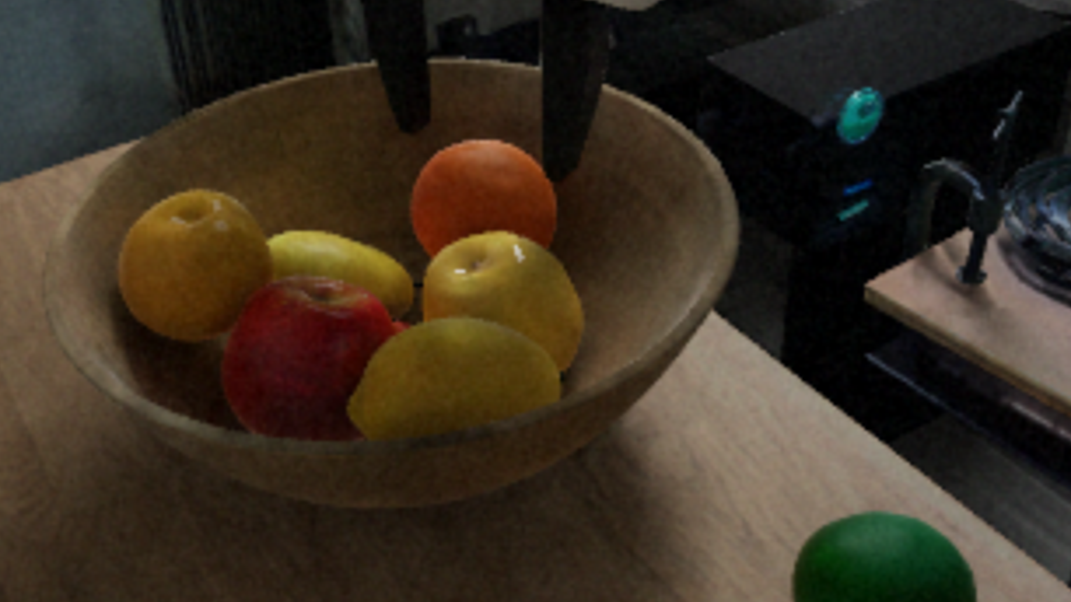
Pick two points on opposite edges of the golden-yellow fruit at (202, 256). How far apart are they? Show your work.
Real span: about 7.1 cm
Opposite edges: (140, 319), (247, 212)
Span in the image = sqrt((247 - 140)^2 + (319 - 212)^2) = 151 px
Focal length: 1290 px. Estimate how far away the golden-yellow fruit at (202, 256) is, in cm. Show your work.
Distance from the camera = focal length * real span / span in the image = 1290 * 7.1 / 151 = 60.7 cm
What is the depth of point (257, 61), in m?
2.171
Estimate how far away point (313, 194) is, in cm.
71.4
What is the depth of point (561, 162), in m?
0.609
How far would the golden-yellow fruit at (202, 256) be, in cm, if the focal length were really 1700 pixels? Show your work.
Distance from the camera = focal length * real span / span in the image = 1700 * 7.1 / 151 = 79.9 cm
